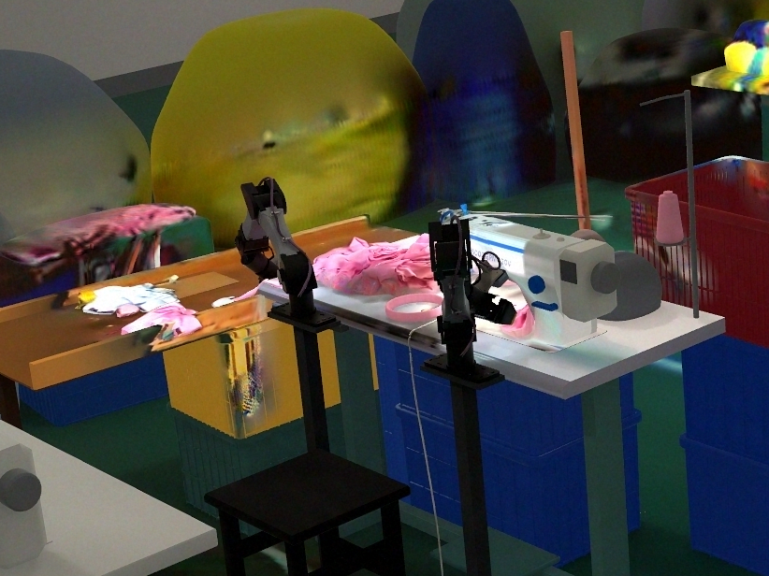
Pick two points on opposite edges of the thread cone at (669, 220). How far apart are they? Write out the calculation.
Real size ≈ 12.8 cm
Edge pixels: (669, 190), (669, 244)
Size in the image = 244 - 190 = 54 px
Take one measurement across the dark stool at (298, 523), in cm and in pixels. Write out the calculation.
Real size ≈ 44.2 cm
Edge pixels: (219, 523), (401, 523)
Size in the image = 401 - 219 = 182 px
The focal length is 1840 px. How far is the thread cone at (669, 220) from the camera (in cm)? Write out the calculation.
Depth = focal length · real size / size in the image = 1840 · 12.8 / 54 = 436.1 cm
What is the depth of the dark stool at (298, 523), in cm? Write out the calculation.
Depth = focal length · real size / size in the image = 1840 · 44.2 / 182 = 446.9 cm
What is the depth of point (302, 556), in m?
4.28
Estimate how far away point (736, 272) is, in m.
4.55
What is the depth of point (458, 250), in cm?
399.4
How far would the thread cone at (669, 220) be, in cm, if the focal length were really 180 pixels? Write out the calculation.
Depth = focal length · real size / size in the image = 180 · 12.8 / 54 = 42.7 cm
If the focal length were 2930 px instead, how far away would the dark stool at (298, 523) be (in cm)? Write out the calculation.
Depth = focal length · real size / size in the image = 2930 · 44.2 / 182 = 711.6 cm
